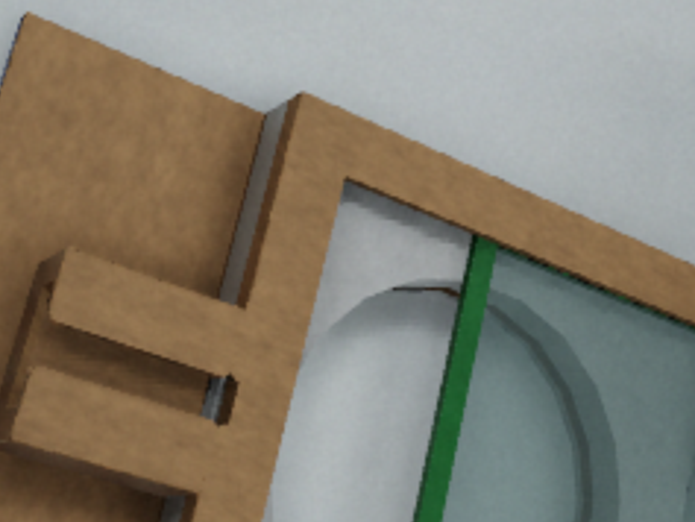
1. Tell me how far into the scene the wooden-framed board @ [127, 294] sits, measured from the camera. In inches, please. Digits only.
11.5
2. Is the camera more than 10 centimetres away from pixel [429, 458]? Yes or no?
Yes.
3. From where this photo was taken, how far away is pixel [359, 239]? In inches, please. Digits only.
12.9
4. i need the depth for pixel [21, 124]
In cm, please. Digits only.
30.7
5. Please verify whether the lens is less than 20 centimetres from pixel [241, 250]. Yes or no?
No.
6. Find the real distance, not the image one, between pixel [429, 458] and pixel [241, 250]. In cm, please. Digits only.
6.4
